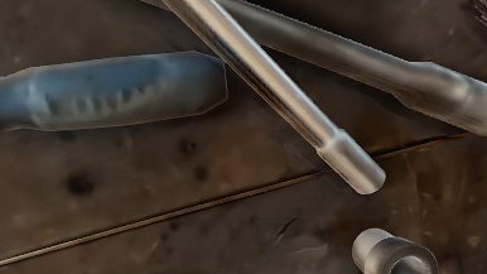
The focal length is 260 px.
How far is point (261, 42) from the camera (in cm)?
13.9
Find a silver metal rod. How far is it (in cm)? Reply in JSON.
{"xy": [220, 20], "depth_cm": 10.2}
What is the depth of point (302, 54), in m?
0.137
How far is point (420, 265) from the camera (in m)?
0.129
